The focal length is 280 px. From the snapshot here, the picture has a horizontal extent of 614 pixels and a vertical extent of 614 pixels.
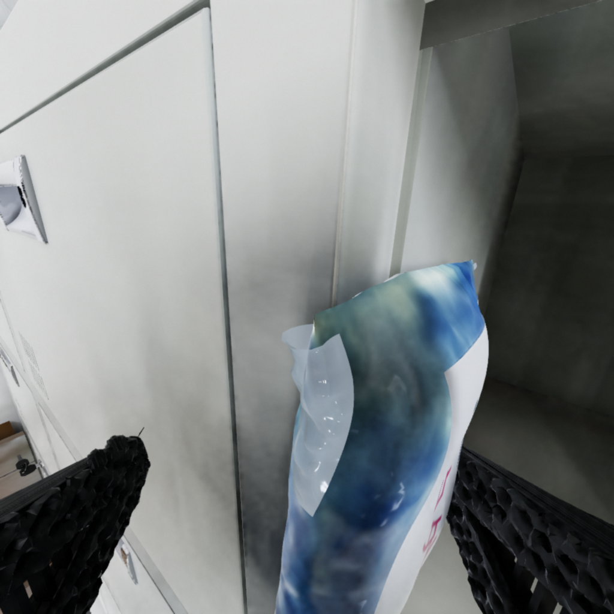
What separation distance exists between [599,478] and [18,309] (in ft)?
1.88

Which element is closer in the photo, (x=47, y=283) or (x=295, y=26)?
(x=295, y=26)

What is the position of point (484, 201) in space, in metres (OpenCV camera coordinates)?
(0.094, -0.056, 0.149)

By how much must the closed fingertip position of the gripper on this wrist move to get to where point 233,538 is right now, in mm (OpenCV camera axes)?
(-21, 35, 11)

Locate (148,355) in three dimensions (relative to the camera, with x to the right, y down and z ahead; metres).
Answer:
(-0.059, 0.018, 0.105)

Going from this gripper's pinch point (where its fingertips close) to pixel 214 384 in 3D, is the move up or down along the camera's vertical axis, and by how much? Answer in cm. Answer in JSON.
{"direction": "up", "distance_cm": 2.4}

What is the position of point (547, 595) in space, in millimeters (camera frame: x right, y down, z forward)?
(47, 56, 55)

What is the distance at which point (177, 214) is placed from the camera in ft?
0.23

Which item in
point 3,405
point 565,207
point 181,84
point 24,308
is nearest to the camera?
point 181,84

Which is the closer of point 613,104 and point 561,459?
point 613,104

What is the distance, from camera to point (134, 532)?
0.660 feet

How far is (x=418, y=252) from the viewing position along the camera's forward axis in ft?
0.24

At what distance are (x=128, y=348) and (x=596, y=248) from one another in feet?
1.49

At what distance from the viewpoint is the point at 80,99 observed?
87 mm

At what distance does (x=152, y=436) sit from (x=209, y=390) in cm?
6.6

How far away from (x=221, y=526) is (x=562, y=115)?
0.969 ft

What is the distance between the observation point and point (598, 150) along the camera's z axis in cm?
27.7

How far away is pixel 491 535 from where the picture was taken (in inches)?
2.78

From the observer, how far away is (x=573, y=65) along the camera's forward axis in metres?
0.12

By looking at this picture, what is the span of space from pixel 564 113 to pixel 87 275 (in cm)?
28.7

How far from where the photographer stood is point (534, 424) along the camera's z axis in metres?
0.33

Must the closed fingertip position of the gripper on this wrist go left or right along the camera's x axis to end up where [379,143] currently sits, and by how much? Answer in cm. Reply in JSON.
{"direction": "right", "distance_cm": 1.7}

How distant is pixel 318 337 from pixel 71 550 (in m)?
0.08

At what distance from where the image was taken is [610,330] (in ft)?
1.07

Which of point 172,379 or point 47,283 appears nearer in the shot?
point 172,379

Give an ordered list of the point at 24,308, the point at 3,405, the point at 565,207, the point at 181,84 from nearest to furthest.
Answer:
the point at 181,84 < the point at 24,308 < the point at 565,207 < the point at 3,405

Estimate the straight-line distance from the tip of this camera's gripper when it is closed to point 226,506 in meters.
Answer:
0.03
